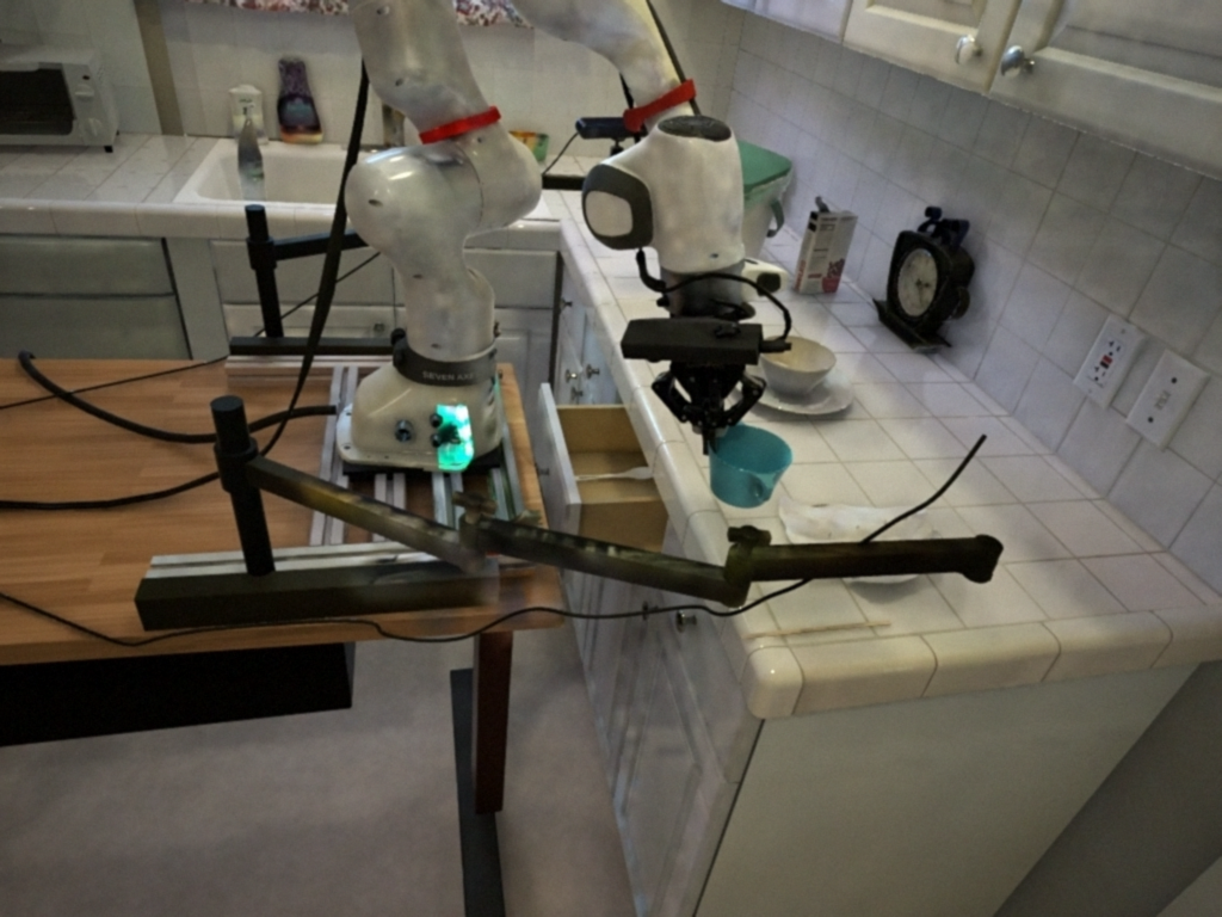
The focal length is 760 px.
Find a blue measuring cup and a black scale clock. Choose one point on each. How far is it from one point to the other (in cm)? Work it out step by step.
Blue measuring cup: pixel (765, 456), depth ≈ 91.2 cm
Black scale clock: pixel (920, 312), depth ≈ 142.8 cm
Difference across the image ≈ 47.8 cm
Depth difference = 142.8 - 91.2 = 51.6 cm
Distance = sqrt(difference across the image^2 + depth difference^2) = sqrt(47.8^2 + 51.6^2) = 70.3 cm
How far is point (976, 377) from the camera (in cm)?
135.0
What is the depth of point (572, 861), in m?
1.52
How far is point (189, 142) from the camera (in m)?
2.04
